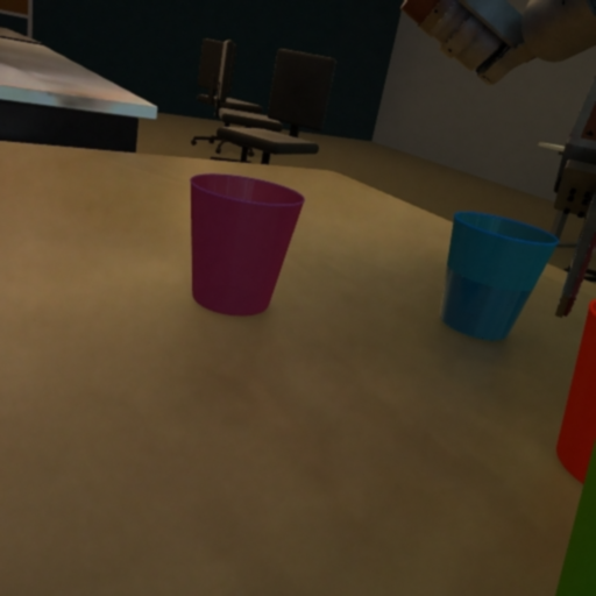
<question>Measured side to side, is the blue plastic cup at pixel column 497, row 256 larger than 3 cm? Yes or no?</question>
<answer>yes</answer>
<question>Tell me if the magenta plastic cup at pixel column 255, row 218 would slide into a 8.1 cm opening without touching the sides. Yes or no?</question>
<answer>yes</answer>
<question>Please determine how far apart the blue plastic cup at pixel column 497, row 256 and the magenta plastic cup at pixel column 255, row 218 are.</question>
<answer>approx. 17.3 cm</answer>
